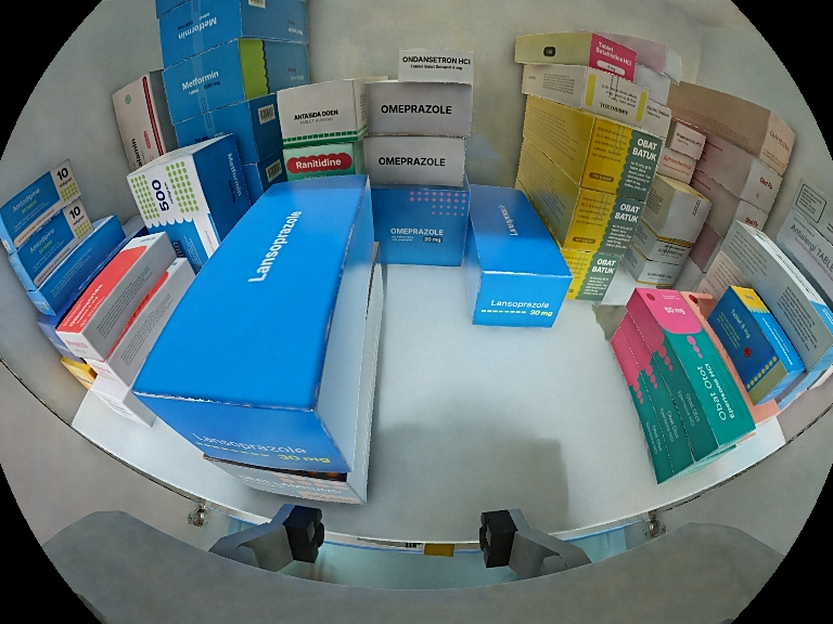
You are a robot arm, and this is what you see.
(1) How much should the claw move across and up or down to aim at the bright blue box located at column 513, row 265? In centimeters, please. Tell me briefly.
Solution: Shift 8.0 centimeters right and 12.3 centimeters up.
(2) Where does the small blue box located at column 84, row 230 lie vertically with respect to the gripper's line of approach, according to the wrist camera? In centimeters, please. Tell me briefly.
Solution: A correction of 16.1 centimeters up.
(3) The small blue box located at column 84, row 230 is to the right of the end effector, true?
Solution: No
